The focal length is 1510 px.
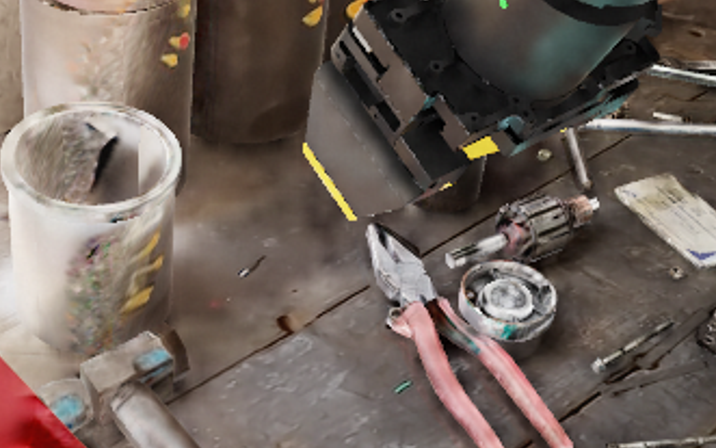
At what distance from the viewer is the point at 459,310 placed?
37.59 inches

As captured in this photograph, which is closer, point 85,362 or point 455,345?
point 85,362

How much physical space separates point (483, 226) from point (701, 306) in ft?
0.480

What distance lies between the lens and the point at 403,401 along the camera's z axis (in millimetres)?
891

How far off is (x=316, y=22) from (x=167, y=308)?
0.237m

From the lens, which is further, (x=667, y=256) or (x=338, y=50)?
(x=667, y=256)

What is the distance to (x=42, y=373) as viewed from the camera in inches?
34.45

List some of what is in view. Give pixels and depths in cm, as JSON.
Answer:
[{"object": "round metal end cover", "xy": [522, 312], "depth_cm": 92.0}, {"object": "open-topped tumbler", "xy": [124, 182], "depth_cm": 91.9}]

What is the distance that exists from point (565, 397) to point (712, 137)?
0.990 feet

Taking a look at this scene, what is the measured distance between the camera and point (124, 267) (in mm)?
851

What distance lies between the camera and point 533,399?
88.5 cm

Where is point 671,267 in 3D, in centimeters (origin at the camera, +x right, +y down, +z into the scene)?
(20.2, 2.7, 100.8)

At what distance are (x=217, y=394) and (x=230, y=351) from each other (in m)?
0.036

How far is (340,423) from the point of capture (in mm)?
873

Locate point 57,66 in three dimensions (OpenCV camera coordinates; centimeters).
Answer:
(-18.3, -9.6, 90.4)

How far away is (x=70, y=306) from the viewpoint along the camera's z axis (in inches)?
34.03

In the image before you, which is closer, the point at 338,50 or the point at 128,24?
the point at 338,50

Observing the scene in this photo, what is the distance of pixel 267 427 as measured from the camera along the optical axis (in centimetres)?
86.4
